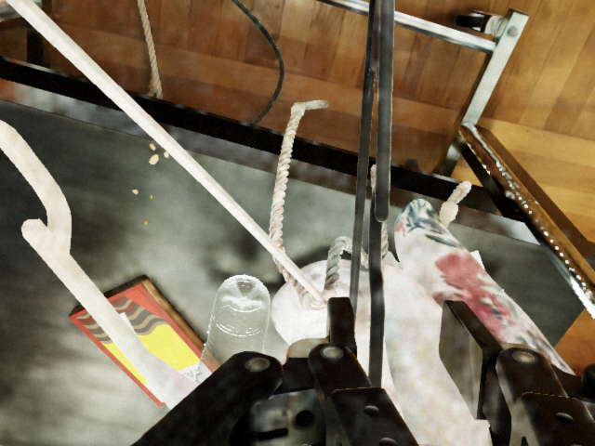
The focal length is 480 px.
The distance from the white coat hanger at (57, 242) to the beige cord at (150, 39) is 80 cm.
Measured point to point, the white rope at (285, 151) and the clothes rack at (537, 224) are 28 cm apart.
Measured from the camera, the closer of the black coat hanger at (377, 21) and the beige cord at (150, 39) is the black coat hanger.
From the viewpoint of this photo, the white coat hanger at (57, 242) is 14 cm away.
